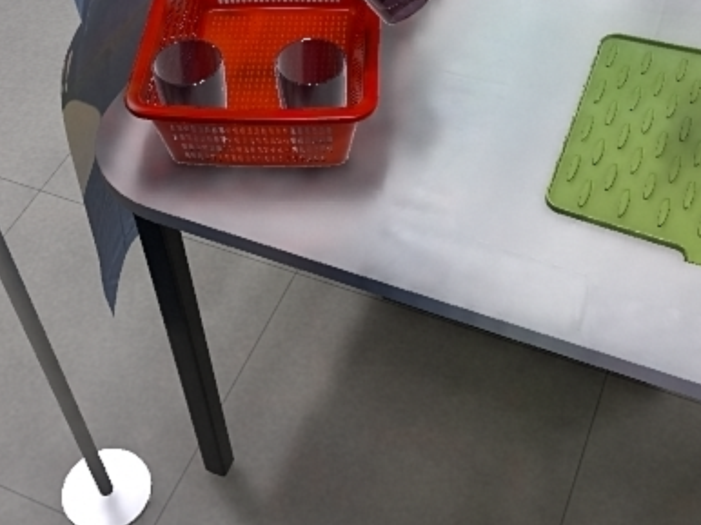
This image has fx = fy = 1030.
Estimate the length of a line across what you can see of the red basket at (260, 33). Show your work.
True size ~ 26.7 cm
Edges: (139, 42), (379, 49)
Size in the image = sqrt((379 - 139)**2 + (49 - 42)**2) = 240 px
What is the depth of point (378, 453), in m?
1.74
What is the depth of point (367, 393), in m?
1.81
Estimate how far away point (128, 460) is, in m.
1.75
